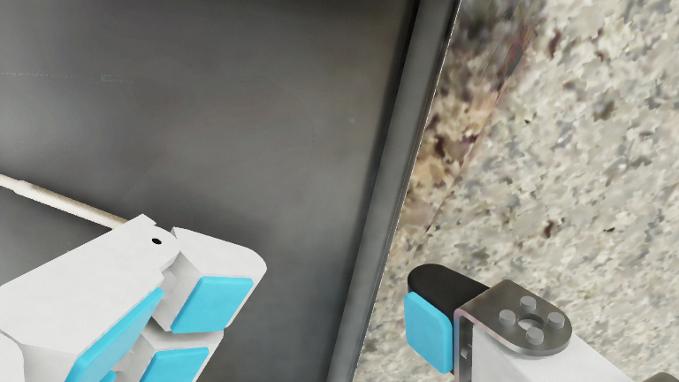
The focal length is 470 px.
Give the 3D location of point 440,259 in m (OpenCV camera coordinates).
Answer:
(0.046, 0.031, 0.213)

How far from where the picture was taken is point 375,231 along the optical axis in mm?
182

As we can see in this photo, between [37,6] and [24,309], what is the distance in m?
0.089

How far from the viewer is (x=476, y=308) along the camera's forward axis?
12.5 cm

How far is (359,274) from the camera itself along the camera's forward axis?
7.76 inches

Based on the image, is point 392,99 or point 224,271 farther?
point 392,99

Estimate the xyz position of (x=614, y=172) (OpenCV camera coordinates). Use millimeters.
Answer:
(119, -8, 204)

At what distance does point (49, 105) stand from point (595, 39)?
187 millimetres

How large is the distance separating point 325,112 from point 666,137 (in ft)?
0.484

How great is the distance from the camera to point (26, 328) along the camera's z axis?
89 mm

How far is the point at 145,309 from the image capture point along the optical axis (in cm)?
11.3

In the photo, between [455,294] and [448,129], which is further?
[448,129]

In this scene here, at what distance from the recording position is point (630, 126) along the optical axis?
7.61 inches

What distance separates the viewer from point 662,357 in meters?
0.285

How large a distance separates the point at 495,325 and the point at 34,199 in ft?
0.496

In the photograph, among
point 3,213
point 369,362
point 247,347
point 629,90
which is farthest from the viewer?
point 369,362

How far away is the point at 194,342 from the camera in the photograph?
15.4 centimetres

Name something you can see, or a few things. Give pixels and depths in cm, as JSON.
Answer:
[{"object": "thin metallic rod", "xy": [26, 190], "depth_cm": 15.6}]
